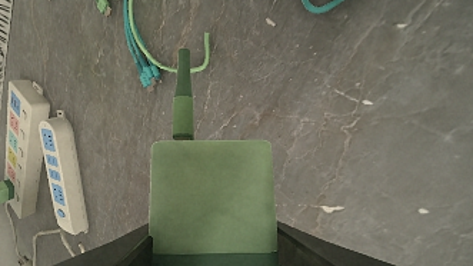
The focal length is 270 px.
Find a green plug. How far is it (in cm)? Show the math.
Pixel: (225, 190)
Edge pixels: (150, 190), (274, 190)
Size in pixels = 274 − 150 = 124 px
Actual size ≈ 3.8 cm
Depth = focal length × actual size / size in pixels = 270 × 3.8 / 124 = 8.3 cm
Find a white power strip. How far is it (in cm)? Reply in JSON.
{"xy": [19, 138], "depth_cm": 46.5}
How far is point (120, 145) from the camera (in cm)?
34.9
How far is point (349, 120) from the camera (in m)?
0.186
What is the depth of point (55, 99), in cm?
42.4
